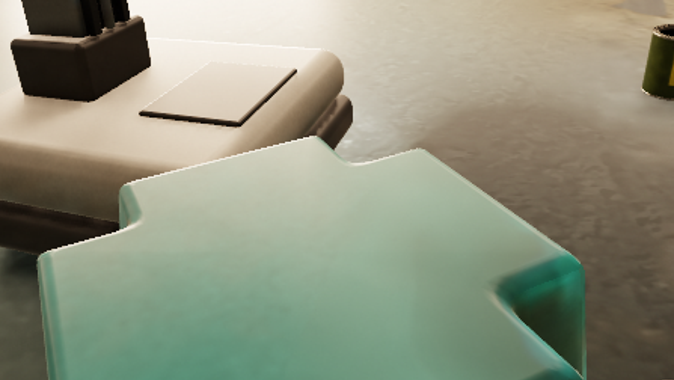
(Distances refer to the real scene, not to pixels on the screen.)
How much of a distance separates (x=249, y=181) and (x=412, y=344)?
0.169 m

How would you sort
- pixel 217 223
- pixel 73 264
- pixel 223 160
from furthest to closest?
pixel 223 160
pixel 217 223
pixel 73 264

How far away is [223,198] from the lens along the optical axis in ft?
1.280

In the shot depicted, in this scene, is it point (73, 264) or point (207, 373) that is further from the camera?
point (73, 264)

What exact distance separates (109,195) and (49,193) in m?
0.090

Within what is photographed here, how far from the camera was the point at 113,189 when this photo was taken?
27.67 inches

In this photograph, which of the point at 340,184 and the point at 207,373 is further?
the point at 340,184

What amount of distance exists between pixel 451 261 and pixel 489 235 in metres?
0.032

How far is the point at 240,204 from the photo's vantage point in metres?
0.384

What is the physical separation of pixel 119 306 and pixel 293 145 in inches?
7.17

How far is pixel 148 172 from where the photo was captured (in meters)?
0.694

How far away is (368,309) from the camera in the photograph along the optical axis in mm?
302

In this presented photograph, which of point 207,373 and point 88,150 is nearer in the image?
point 207,373

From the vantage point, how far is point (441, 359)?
0.904ft

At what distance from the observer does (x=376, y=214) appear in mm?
370

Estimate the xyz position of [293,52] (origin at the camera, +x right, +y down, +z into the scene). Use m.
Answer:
(-0.072, -0.225, 1.009)

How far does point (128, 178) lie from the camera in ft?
2.289

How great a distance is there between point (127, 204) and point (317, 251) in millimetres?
136

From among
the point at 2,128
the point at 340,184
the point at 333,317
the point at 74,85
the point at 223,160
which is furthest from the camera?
the point at 74,85

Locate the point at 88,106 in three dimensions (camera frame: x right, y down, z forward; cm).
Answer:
(-34.5, -11.6, 84.8)

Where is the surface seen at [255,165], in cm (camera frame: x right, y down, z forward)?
(-5.6, -1.7, 42.5)

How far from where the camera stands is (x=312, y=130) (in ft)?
3.129

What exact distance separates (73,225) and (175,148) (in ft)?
0.539
